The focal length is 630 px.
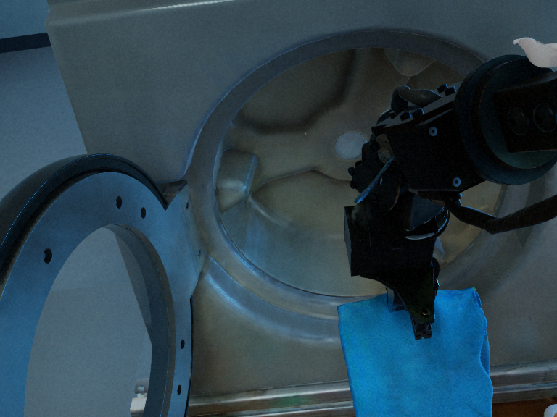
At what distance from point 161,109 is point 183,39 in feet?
0.167

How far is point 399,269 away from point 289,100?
0.720 feet

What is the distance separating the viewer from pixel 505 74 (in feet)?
0.775

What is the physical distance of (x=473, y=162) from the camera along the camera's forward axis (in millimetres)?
240

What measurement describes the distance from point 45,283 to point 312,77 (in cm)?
32.1

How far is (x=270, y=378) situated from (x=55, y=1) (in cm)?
35.2

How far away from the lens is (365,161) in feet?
1.110

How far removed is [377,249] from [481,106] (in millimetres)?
146

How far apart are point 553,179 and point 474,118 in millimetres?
249

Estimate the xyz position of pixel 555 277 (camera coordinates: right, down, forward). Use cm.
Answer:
(22.1, 5.5, 49.9)

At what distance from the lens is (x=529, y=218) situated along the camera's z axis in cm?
24.2

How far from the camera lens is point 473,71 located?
0.241 meters

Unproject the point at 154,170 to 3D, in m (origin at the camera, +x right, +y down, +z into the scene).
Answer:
(-0.088, -0.027, 0.444)

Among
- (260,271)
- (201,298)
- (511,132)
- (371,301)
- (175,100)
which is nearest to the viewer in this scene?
(511,132)

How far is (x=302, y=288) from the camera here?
0.560 m

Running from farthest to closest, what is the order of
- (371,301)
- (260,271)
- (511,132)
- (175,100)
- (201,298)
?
(260,271), (201,298), (371,301), (175,100), (511,132)

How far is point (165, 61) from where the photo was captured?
401 millimetres

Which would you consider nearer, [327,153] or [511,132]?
[511,132]

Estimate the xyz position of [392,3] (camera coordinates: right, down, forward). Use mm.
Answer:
(69, -126, 383)

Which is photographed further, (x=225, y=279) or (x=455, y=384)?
(x=225, y=279)

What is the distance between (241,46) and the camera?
1.302ft

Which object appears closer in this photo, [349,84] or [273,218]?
[349,84]

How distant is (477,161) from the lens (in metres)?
0.241
